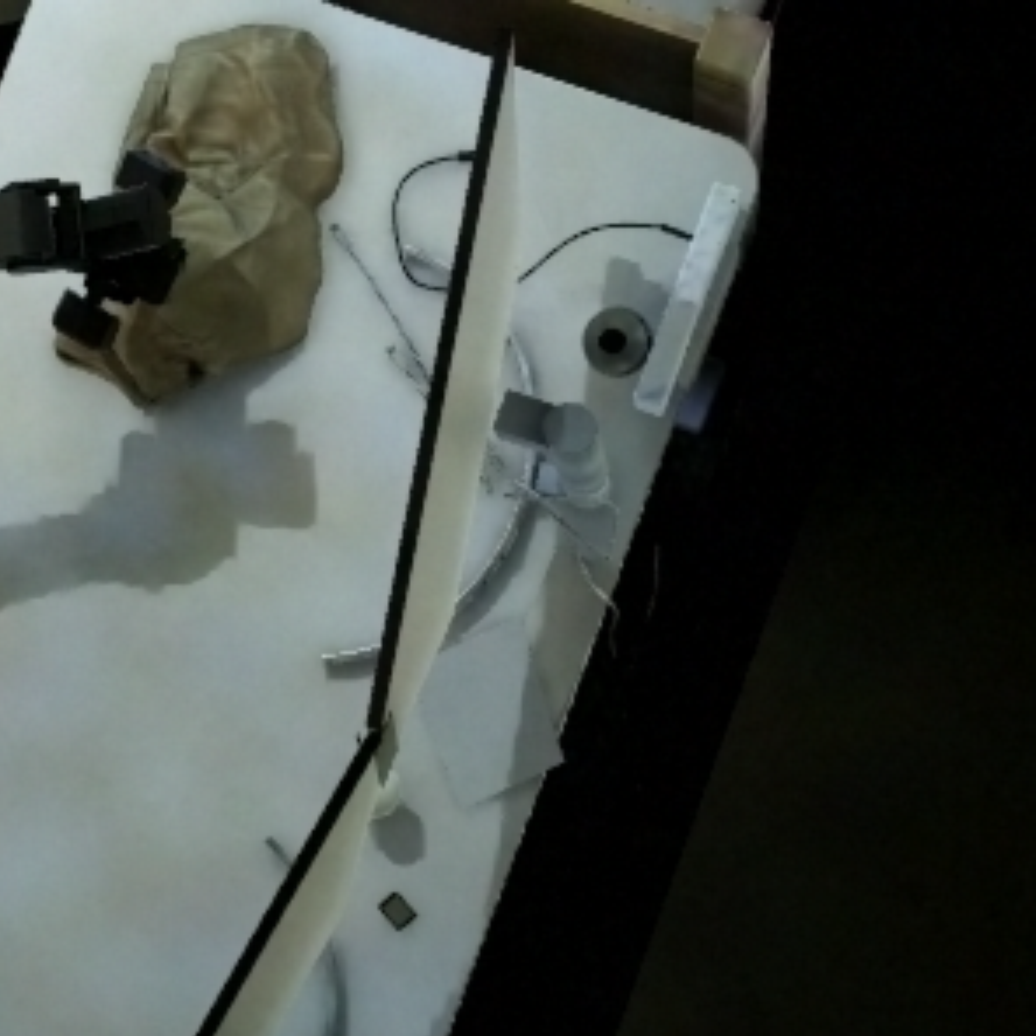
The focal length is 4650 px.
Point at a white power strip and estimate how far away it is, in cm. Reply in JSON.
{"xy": [719, 215], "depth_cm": 438.8}
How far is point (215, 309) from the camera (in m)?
4.45
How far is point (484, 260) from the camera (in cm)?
396.7
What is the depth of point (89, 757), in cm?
449.0
